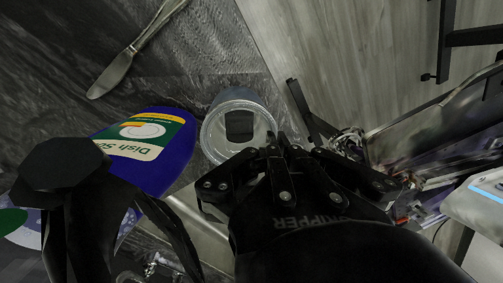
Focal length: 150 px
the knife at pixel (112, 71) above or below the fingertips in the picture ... above
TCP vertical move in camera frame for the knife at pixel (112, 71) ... up
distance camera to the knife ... 21.0 cm
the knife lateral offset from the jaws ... left: 22.2 cm
